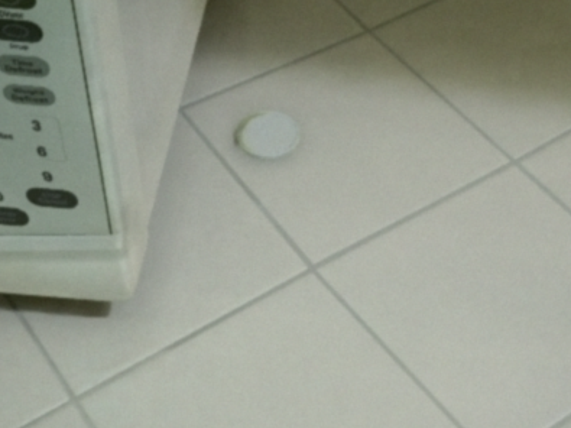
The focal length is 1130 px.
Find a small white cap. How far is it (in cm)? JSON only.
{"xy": [271, 132], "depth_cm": 50.9}
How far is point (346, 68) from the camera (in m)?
0.54
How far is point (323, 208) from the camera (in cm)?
48.4
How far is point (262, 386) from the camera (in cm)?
42.3
